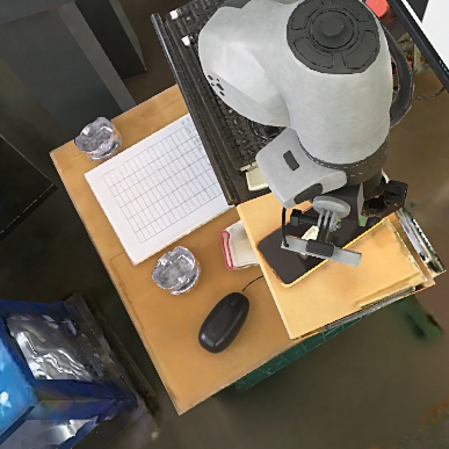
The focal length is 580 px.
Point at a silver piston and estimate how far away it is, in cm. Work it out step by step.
Location: (98, 135)
Endpoints: (84, 156), (114, 126)
Apparent size = √((114 − 84)² + (156 − 126)²) = 42 px
Physical size ≈ 7.9 cm
Depth = focal length × physical size ÷ apparent size = 580 × 7.9 ÷ 42 = 109.1 cm
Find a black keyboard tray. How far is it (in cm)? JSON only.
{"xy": [237, 189], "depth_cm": 86.4}
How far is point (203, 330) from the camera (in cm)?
95.7
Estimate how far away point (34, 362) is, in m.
1.25
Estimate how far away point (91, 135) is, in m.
1.12
